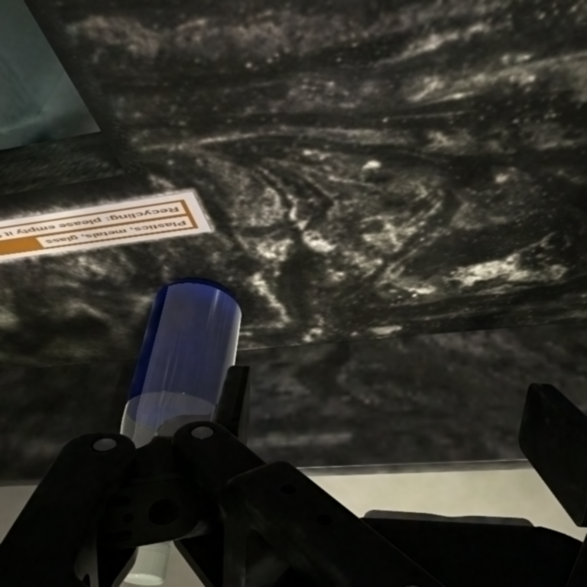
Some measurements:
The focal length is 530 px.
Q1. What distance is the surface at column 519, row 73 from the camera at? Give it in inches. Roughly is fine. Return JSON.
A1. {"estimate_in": 9}

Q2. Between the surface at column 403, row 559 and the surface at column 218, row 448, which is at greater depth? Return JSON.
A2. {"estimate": "surface at column 218, row 448"}

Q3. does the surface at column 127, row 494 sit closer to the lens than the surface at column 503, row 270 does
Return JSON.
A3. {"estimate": true}

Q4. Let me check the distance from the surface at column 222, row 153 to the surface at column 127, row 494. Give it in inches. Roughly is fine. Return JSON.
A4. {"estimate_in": 8}

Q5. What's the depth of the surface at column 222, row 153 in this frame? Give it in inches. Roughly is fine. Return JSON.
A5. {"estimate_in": 11}

